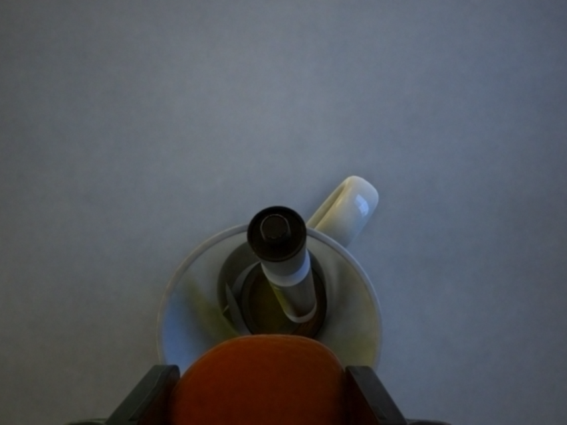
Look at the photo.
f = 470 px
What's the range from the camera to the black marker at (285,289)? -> About 177 mm from the camera.
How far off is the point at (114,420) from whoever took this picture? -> The point at (114,420) sits about 86 mm away.
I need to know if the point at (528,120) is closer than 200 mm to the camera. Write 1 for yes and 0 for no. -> 0
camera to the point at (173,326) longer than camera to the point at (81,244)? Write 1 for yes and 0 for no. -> 0
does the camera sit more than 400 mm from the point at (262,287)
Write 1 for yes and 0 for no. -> 0
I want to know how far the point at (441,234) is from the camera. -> 278 mm or so.
